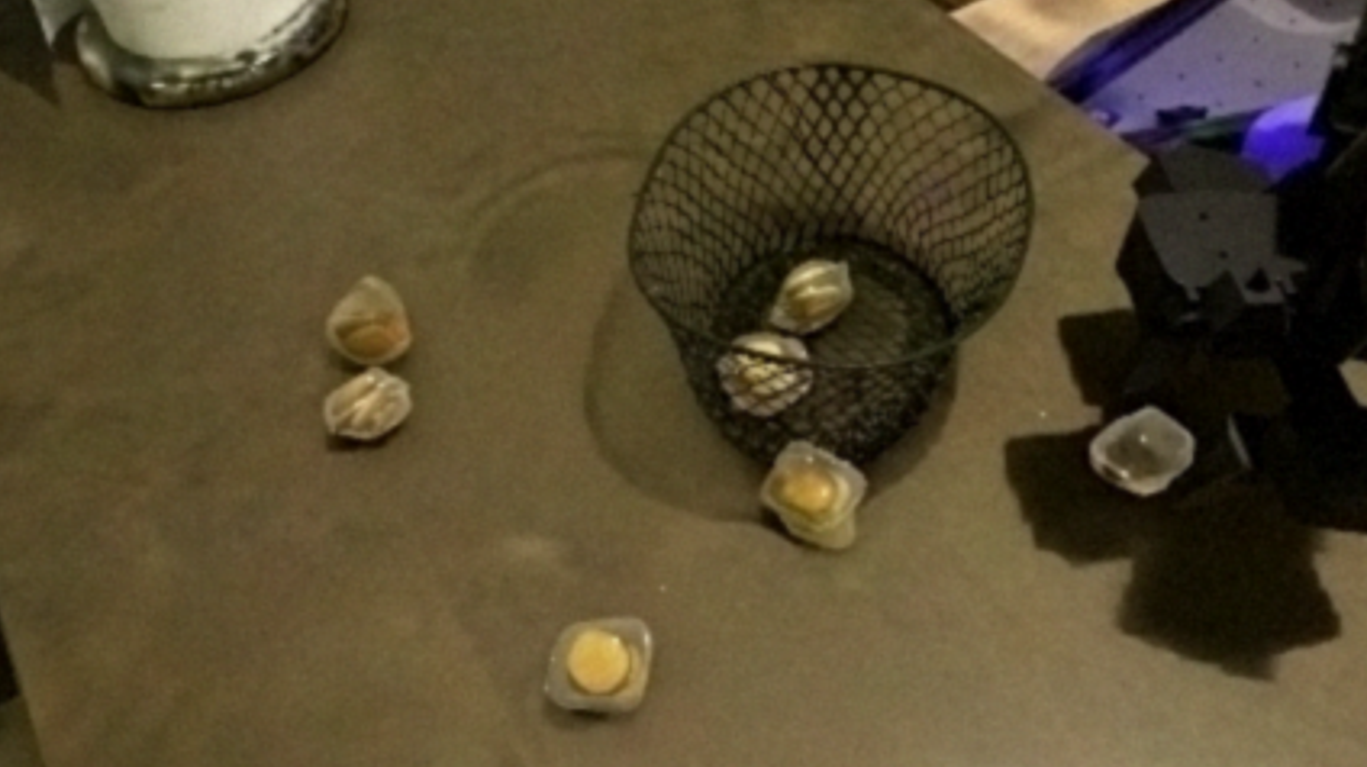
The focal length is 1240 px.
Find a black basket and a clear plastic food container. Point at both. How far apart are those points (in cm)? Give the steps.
Black basket: pixel (939, 349), depth ≈ 49.8 cm
Clear plastic food container: pixel (1126, 459), depth ≈ 56.1 cm
Offset in the image plane ≈ 10.6 cm
Depth offset = 56.1 - 49.8 = 6.3 cm
Total distance = √(offset in the image plane² + depth offset²) = √(10.6² + 6.3²) = 12.3 cm
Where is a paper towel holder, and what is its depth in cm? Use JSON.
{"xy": [98, 49], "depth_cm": 81.3}
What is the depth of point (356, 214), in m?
0.73
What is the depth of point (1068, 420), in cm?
60.0
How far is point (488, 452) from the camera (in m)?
0.61
